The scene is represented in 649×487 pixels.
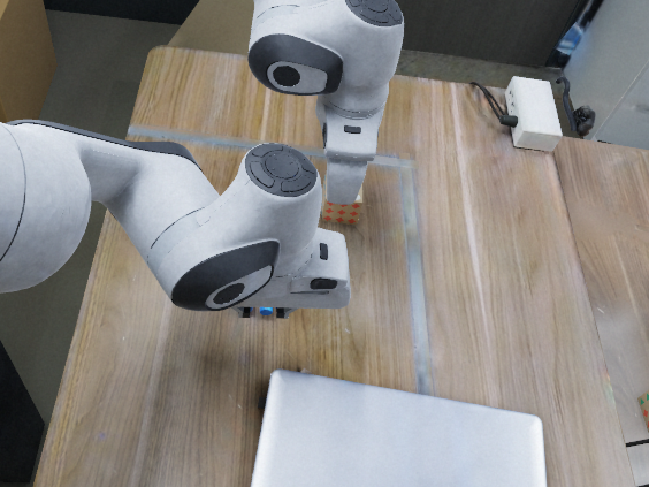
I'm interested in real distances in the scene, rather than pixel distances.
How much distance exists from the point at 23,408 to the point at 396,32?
1.194 m

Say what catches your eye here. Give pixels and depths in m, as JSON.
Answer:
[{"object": "white power strip box", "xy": [536, 109], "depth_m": 1.198}]

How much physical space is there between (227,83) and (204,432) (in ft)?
2.034

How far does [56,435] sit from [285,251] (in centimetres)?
38.6

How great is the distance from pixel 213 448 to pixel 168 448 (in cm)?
5.3

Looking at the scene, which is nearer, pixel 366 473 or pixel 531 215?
pixel 366 473

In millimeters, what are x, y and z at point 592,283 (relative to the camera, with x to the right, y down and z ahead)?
(469, 70, 1205)

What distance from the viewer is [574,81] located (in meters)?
2.537

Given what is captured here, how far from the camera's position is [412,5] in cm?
249.0

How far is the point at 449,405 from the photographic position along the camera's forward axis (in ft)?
2.908

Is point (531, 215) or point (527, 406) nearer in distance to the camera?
point (527, 406)

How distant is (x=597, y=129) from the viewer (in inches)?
93.14

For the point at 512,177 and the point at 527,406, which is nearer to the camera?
the point at 527,406

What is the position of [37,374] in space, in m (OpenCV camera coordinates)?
(-0.730, 0.333, 1.740)

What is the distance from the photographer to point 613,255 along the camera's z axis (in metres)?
1.249

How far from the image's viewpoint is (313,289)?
0.758 meters

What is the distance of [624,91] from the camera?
2223mm

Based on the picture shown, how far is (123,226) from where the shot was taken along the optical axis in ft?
2.159
